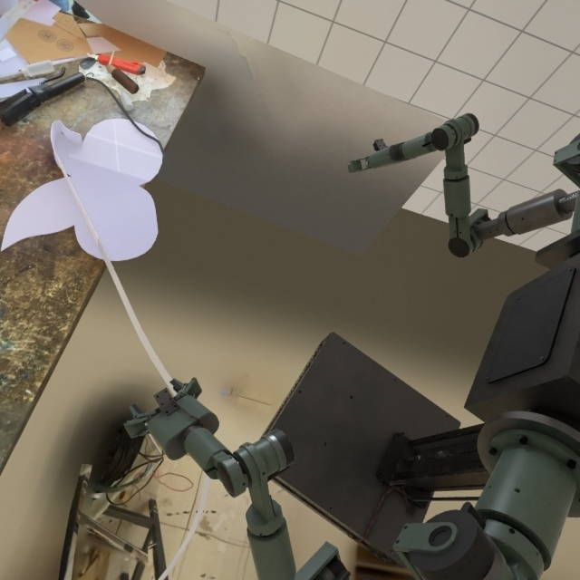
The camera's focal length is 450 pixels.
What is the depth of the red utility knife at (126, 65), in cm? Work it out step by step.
Actual span ≈ 10.6 cm
Endpoints: (111, 62), (145, 70)
Span in pixels = √((145 − 111)² + (70 − 62)²) = 35 px
Depth = focal length × actual span / span in pixels = 450 × 10.6 / 35 = 136.3 cm
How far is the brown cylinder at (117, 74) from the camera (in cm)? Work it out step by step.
Actual span ≈ 12.2 cm
Endpoints: (106, 65), (137, 91)
Span in pixels = √((137 − 106)² + (91 − 65)²) = 40 px
Depth = focal length × actual span / span in pixels = 450 × 12.2 / 40 = 137.2 cm
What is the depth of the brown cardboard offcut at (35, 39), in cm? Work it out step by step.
Actual span ≈ 21.8 cm
Endpoints: (10, 44), (82, 32)
Span in pixels = √((82 − 10)² + (44 − 32)²) = 73 px
Depth = focal length × actual span / span in pixels = 450 × 21.8 / 73 = 134.4 cm
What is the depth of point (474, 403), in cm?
74.8
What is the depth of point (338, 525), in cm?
148.5
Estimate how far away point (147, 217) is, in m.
1.26
